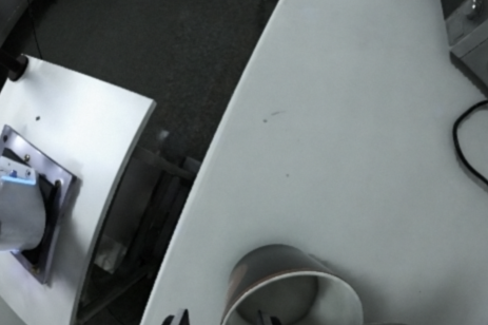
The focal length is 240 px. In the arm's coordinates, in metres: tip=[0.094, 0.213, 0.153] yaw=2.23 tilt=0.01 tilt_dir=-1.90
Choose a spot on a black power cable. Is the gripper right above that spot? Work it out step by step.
Black power cable: pixel (479, 176)
Where the gripper would land: (227, 289)
Gap right in the image: about 0.333 m
Gap up in the image: about 0.099 m
Image right, in the arm's axes = (cos(yaw), sin(yaw)) = (cos(2.23), sin(2.23)) = (-0.612, 0.790)
Image up, in the arm's axes = (-sin(yaw), cos(yaw)) = (-0.790, -0.612)
Move = gap right * image right + gap up * image up = 0.333 * (-0.612, 0.790) + 0.099 * (-0.790, -0.612) = (-0.282, 0.202) m
New position = tip + move = (0.094, 0.213) + (-0.282, 0.202) = (-0.188, 0.415) m
Distance to move = sqrt((-0.282)^2 + 0.202^2) = 0.347 m
Lined up (within 0.02 m)? 0.347 >= 0.02, so no
